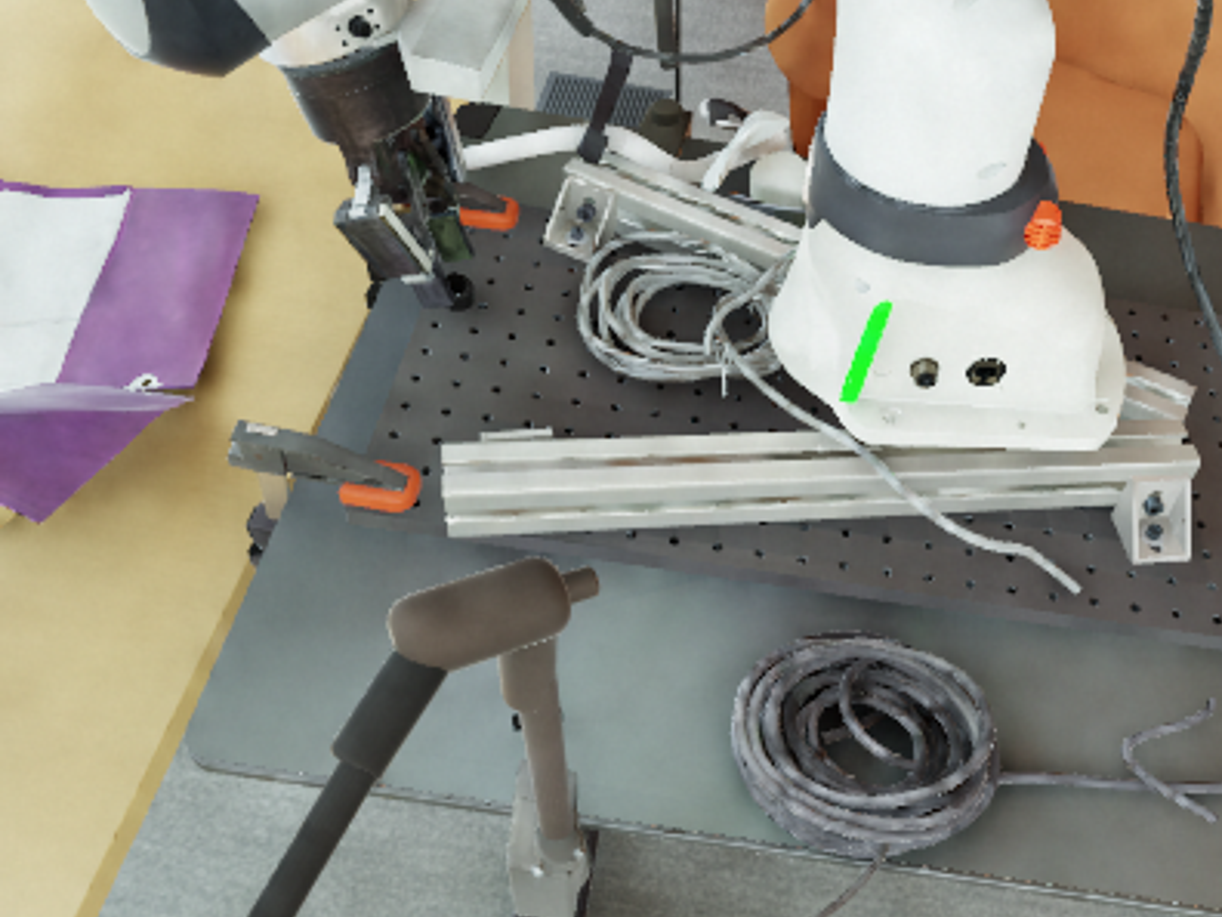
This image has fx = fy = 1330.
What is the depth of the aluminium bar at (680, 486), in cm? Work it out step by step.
Actual size: about 5.2 cm
Opposite edges: (678, 435), (683, 524)
Apparent size = sqrt((683 - 678)^2 + (524 - 435)^2) = 89 px
Distance from the camera = focal length * actual size / apparent size = 1330 * 5.2 / 89 = 77.7 cm
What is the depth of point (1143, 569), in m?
0.818
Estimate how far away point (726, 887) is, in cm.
154.7
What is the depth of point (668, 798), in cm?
69.0
